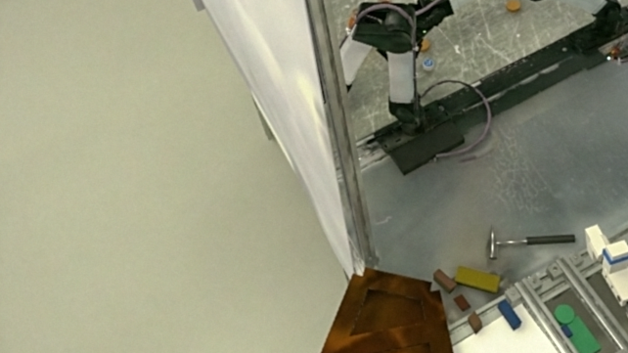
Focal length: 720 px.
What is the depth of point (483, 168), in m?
1.77
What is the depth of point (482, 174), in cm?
176.4
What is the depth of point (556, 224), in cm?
168.0
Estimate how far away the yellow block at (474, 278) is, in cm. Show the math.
Physical size ≈ 9.7 cm
Edge pixels: (455, 274), (498, 285)
Apparent size = √((498 − 455)² + (285 − 274)²) = 44 px
Distance from the camera = focal length × physical size ÷ apparent size = 720 × 9.7 ÷ 44 = 158.7 cm
